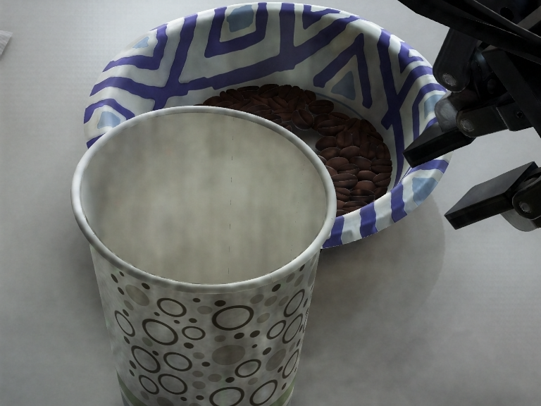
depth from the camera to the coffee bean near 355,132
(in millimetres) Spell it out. eight hundred sixty-nine millimetres
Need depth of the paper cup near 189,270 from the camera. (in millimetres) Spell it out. seven hundred fifty-nine millimetres
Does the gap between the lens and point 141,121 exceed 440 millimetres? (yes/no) yes
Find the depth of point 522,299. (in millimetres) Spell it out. eight hundred ten millimetres
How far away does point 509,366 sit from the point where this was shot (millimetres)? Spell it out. seven hundred eighty-five millimetres
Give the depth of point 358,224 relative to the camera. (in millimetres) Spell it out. seven hundred eighty-eight millimetres
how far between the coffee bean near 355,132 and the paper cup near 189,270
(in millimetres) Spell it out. one hundred forty millimetres
